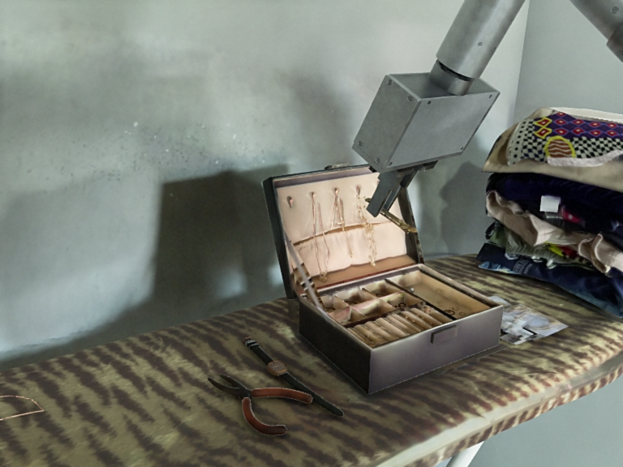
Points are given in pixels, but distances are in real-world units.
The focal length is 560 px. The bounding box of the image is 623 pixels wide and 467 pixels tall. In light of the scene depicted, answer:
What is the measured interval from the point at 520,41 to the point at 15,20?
97.6 centimetres

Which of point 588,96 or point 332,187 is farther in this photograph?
point 588,96

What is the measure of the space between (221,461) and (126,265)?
0.358 meters

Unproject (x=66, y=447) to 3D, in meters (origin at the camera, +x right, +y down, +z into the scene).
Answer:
(-0.222, 0.194, 0.511)

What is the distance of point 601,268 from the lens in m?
0.749

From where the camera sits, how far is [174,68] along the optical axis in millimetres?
735

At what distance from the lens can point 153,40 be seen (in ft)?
2.325

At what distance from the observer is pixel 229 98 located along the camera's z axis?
0.799 meters

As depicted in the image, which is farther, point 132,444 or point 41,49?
point 41,49

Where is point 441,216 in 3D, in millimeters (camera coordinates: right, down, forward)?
(275, -35, 1189)

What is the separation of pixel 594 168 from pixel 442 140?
0.999 ft

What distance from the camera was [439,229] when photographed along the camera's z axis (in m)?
1.195

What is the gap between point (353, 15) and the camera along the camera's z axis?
0.896 meters

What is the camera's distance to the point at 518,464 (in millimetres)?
1439

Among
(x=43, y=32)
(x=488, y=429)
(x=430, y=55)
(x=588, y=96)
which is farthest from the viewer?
(x=588, y=96)

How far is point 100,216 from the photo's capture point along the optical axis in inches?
28.67

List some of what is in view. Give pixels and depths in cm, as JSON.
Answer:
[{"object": "jewellery box", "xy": [327, 227], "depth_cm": 74.1}, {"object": "folded beige blouse", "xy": [523, 227], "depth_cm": 86.0}, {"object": "beige cloth", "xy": [593, 147], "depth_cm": 75.8}]

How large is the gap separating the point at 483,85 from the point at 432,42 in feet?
1.555
